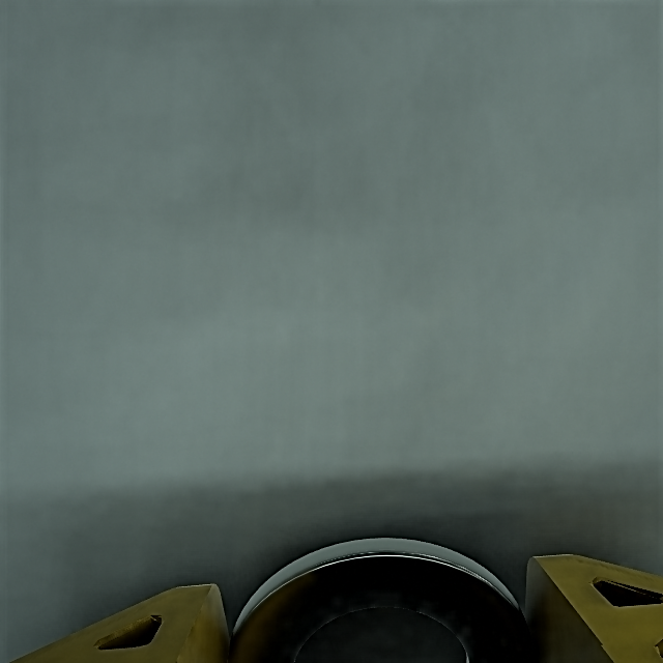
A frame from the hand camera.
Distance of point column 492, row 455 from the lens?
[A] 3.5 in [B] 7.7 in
A
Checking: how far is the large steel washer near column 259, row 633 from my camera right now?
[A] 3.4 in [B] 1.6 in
A
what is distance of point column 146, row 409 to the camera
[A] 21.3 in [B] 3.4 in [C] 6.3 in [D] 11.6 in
B
